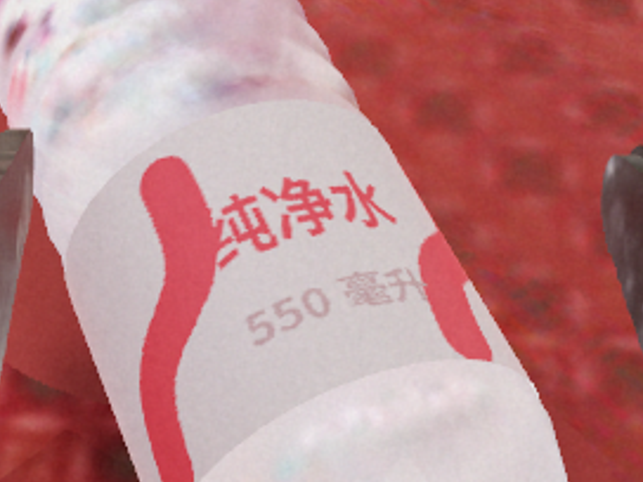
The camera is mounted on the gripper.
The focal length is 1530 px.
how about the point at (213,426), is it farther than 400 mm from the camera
No.

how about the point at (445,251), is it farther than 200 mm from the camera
Yes.

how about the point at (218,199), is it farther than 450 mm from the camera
No.

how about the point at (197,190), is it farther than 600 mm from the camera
No.

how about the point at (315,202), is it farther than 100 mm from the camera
Yes.

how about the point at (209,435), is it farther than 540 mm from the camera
No.

